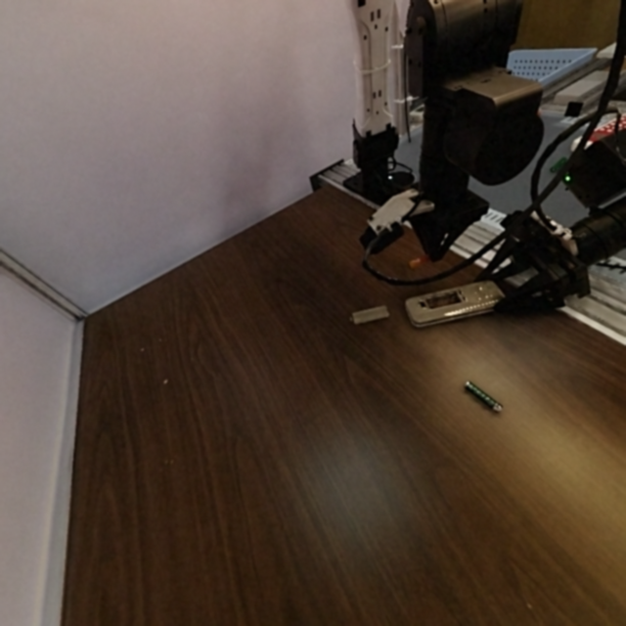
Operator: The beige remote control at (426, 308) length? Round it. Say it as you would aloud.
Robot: five inches
